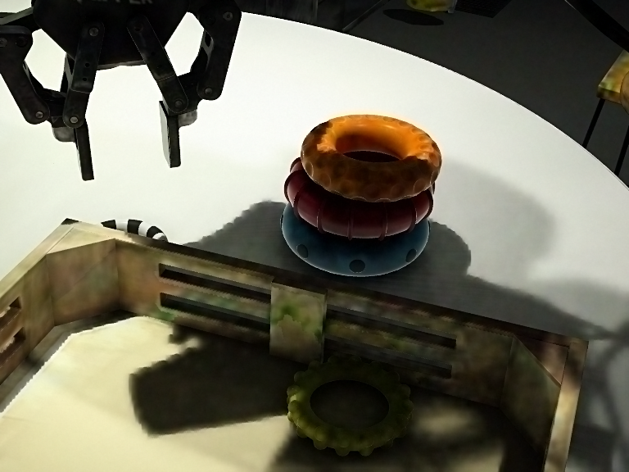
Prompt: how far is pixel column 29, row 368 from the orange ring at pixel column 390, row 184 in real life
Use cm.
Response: 23.2 cm

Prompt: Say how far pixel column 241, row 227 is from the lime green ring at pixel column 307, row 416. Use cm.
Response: 20.6 cm

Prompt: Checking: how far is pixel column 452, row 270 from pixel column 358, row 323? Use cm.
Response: 12.8 cm

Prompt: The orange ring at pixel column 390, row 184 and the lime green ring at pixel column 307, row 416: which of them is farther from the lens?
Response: the orange ring

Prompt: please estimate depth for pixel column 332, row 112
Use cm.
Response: 84.4 cm

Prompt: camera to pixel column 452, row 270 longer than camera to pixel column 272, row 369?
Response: yes

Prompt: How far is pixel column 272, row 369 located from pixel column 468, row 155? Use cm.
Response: 30.3 cm

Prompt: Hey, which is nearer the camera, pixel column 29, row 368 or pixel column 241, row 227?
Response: pixel column 29, row 368

